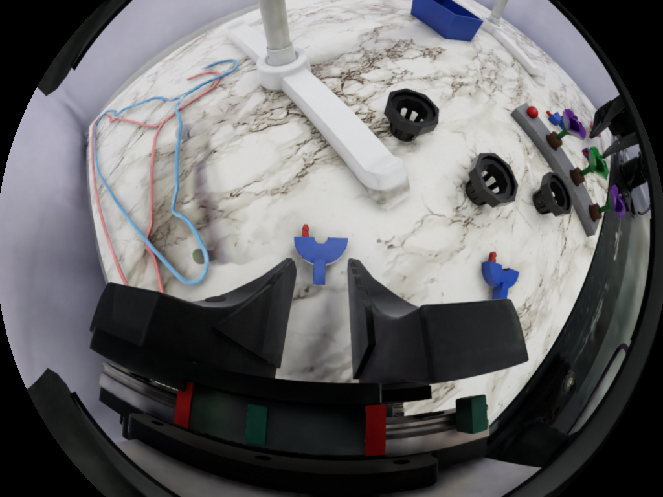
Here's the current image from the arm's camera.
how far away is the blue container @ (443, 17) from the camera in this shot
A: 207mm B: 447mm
A
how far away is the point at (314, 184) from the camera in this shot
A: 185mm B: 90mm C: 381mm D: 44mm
A
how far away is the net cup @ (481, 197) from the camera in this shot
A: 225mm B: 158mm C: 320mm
B
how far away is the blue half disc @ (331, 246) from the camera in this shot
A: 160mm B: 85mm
A
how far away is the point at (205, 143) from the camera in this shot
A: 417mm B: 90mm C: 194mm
C
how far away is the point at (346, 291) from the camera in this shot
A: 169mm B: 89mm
A
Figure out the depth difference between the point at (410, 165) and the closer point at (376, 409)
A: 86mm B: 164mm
B
